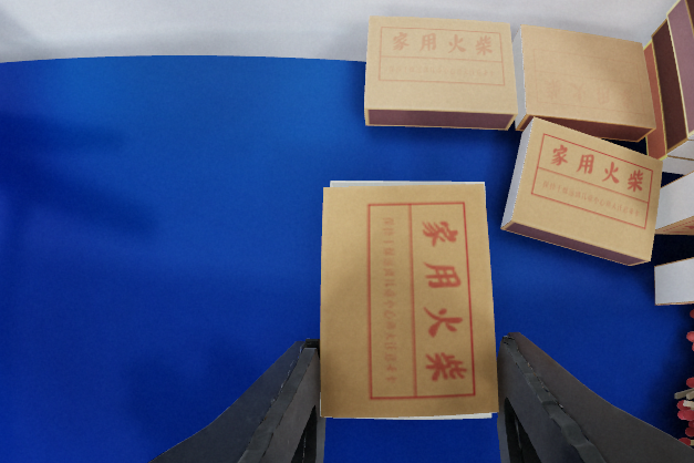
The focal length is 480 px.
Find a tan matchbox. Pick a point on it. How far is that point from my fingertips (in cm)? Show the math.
Where the fingertips would meet: at (408, 361), depth ≈ 9.6 cm
Tan matchbox: at (424, 321), depth ≈ 9.5 cm
Forward = object depth - fingertip depth = 9.5 - 9.6 = -0.1 cm
Right of the fingertips ≈ 0.3 cm
Down from the fingertips ≈ -0.9 cm
Straight-line distance = √(forward² + right² + down²) = √((-0.1)² + 0.3² + (-0.9)²) = 1.0 cm
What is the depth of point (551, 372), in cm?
7.4
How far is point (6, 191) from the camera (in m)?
0.15
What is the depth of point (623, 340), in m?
0.15
